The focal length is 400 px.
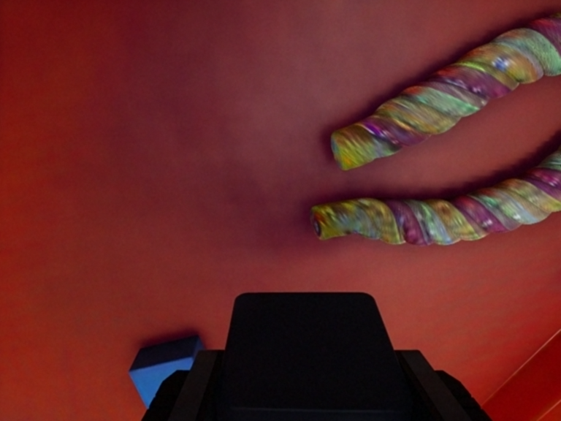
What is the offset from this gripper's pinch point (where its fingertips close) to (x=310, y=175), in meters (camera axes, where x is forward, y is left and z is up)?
(0.055, -0.004, 0.060)

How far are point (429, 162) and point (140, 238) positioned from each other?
0.390 feet

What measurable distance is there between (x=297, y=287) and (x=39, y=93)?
4.88 inches

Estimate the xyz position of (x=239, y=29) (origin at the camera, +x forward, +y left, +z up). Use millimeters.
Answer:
(136, 14, 62)

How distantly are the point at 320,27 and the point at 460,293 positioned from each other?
0.407 ft

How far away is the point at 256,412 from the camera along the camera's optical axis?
8.3 centimetres

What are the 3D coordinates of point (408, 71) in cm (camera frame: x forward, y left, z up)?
(14.1, -4.5, 4.9)

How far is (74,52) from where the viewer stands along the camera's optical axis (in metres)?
0.138

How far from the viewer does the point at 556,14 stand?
0.126 m

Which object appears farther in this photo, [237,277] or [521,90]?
[237,277]

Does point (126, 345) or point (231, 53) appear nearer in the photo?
point (231, 53)

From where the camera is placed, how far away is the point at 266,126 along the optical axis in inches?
5.81

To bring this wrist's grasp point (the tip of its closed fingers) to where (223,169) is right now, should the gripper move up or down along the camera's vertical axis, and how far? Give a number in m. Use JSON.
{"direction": "up", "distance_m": 0.062}

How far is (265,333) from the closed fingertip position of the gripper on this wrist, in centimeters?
1.8

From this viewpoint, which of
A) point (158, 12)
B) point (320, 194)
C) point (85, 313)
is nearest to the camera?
point (158, 12)

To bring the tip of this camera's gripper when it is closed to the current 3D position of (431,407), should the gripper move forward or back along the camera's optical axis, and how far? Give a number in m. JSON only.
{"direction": "back", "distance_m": 0.023}

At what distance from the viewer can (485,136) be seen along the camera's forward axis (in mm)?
149

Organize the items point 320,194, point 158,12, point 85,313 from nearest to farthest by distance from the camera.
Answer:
point 158,12, point 320,194, point 85,313

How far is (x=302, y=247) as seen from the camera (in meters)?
0.166

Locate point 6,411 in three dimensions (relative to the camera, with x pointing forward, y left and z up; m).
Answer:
(0.198, 0.136, -0.100)

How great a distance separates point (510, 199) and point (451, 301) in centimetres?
5.6

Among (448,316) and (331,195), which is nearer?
(331,195)

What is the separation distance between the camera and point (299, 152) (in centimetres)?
15.1

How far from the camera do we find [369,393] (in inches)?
3.37

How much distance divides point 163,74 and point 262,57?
0.116 ft

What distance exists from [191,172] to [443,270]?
0.370 ft

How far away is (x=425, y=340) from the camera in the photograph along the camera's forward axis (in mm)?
183
